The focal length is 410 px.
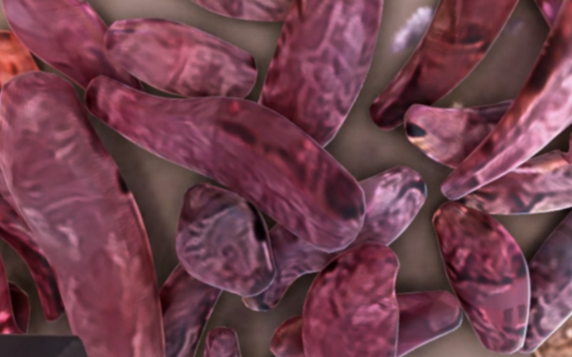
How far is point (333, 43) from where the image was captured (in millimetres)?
143

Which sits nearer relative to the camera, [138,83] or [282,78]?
[282,78]

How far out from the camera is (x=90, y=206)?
165mm

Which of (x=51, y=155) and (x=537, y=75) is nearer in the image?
(x=537, y=75)

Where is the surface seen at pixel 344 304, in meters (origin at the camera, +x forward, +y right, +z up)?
(0.151, 0.022, -0.044)

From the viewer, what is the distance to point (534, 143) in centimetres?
12.6

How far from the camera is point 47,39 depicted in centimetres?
16.6

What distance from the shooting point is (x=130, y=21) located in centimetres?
16.2

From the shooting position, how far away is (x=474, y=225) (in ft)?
0.502

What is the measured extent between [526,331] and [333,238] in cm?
9.3

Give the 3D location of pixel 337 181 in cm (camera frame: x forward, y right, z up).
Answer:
(13.8, 1.8, -0.1)

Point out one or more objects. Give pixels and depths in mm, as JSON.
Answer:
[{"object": "big chili", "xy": [88, 187], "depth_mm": 163}, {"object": "red chili", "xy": [344, 315], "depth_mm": 151}]

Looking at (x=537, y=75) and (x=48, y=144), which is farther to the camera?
(x=48, y=144)

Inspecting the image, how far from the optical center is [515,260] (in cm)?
15.0

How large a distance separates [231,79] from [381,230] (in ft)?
0.273

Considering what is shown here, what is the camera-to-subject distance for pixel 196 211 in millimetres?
164

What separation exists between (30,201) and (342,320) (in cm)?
12.0

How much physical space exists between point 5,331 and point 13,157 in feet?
0.229
